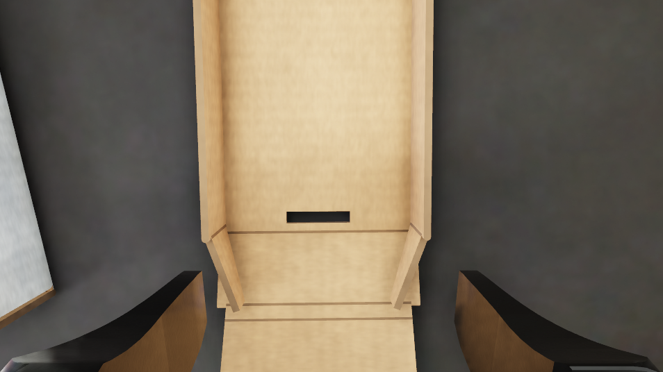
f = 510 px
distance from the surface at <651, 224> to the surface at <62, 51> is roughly 9.5 inches
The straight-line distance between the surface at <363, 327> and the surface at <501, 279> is 2.4 inches.
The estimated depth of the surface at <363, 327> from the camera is 7.5 inches.
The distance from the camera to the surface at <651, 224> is 8.1 inches.
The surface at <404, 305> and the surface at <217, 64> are 4.5 inches apart.
